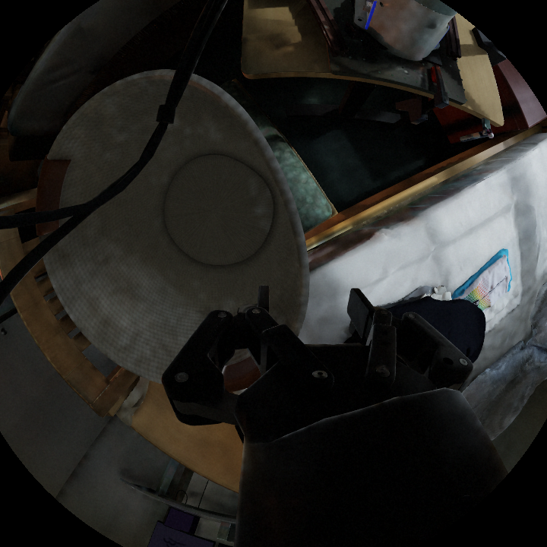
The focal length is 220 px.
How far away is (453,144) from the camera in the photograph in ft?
2.71

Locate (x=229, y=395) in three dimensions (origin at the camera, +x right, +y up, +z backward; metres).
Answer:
(-0.017, -0.046, -0.072)

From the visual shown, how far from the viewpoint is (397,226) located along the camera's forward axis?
48.2 centimetres

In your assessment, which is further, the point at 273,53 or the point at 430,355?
the point at 273,53

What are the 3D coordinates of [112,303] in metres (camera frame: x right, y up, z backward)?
(-0.306, -0.060, -0.334)

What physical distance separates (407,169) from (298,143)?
2.042ft

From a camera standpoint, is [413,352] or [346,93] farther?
[346,93]

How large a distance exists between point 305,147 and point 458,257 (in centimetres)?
88.0

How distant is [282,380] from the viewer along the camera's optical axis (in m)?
0.07

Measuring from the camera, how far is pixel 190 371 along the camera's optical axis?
2.82 inches

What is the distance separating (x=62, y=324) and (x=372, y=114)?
4.476 feet

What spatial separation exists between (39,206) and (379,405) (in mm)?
394

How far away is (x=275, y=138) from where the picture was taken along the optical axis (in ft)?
1.46

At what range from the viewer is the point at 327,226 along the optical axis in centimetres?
69.9

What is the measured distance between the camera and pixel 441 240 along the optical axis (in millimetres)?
455

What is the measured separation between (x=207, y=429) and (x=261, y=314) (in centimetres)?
71.8

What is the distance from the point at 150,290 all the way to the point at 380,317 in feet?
1.49

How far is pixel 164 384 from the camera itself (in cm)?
6.4

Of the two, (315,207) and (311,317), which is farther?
(311,317)

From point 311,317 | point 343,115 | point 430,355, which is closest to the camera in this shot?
point 430,355

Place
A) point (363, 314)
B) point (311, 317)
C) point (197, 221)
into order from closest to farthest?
point (363, 314) → point (197, 221) → point (311, 317)

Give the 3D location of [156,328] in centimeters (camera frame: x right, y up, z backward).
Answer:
(-22.1, -10.6, -36.4)

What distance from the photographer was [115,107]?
153mm
